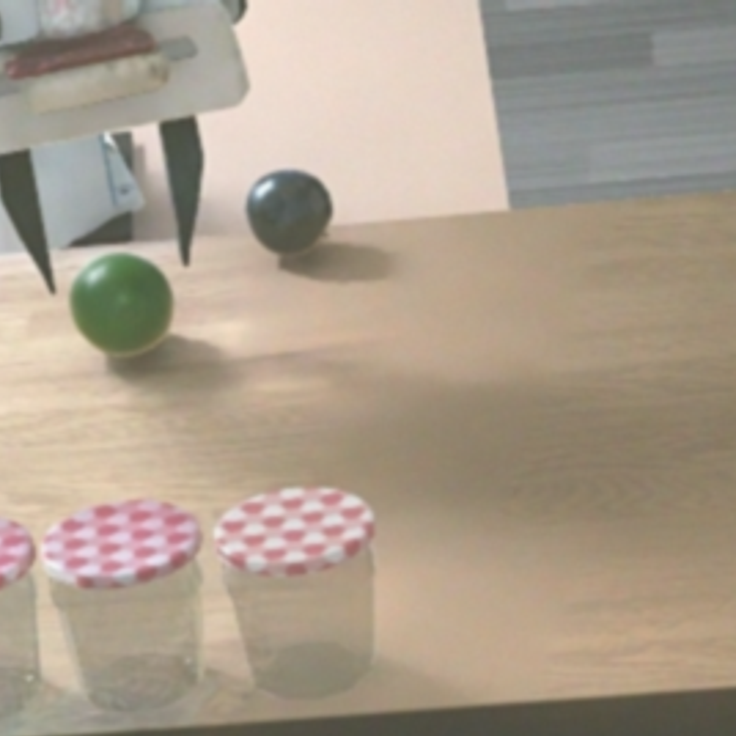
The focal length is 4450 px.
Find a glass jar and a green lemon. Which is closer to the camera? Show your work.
Glass jar: pixel (328, 652), depth ≈ 243.3 cm
Green lemon: pixel (127, 297), depth ≈ 281.8 cm
Depths: 243.3 < 281.8
Closer: glass jar
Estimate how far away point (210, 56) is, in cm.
278.6
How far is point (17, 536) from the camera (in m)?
2.46
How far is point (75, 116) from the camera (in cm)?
278.5
